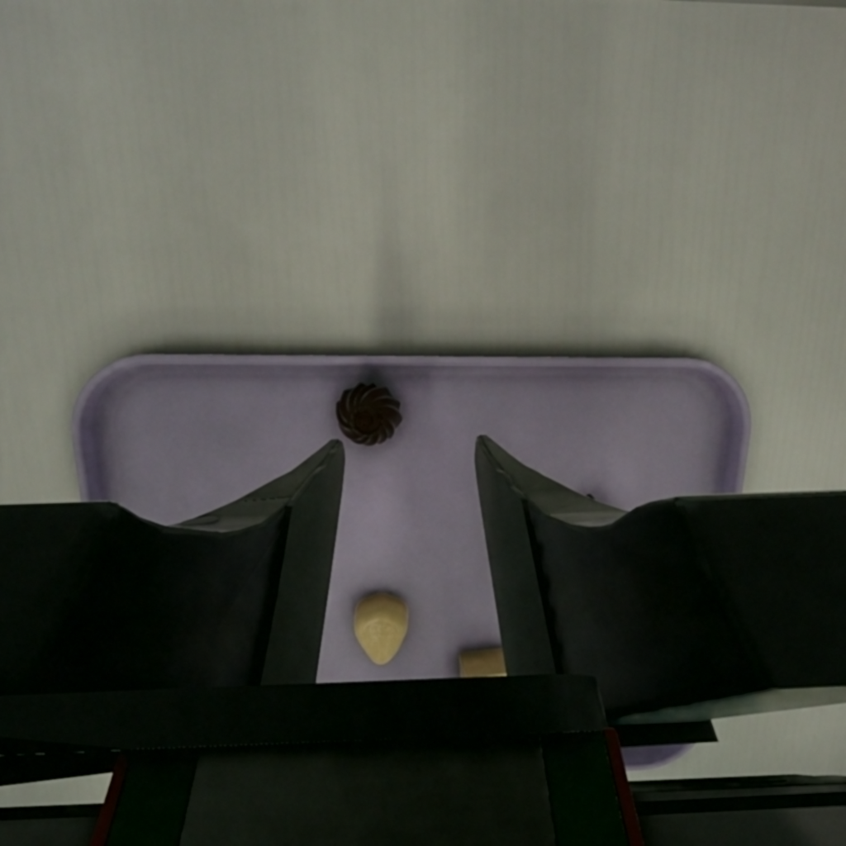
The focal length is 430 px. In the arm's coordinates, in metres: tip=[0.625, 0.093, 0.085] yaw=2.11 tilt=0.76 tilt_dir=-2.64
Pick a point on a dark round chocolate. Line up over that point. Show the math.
Dark round chocolate: at (365, 414)
Spot straight below the gripper: (403, 407)
Gap right in the picture ≈ -0.016 m
Gap up in the picture ≈ 0.000 m
Picture right, in the arm's axes = (cos(yaw), sin(yaw)) = (cos(2.11), sin(2.11)) = (-0.513, 0.858)
Picture up, in the arm's axes = (-sin(yaw), cos(yaw)) = (-0.858, -0.513)
Move = gap right · picture right + gap up · picture up = -0.016 · (-0.513, 0.858) + 0.000 · (-0.858, -0.513) = (0.008, -0.014) m
Goal = tip + move = (0.625, 0.093) + (0.008, -0.014) = (0.633, 0.079) m
Distance to move = √(0.008² + (-0.014)²) = 0.016 m
Already lined up (within 0.02 m)? 0.016 < 0.02, so yes
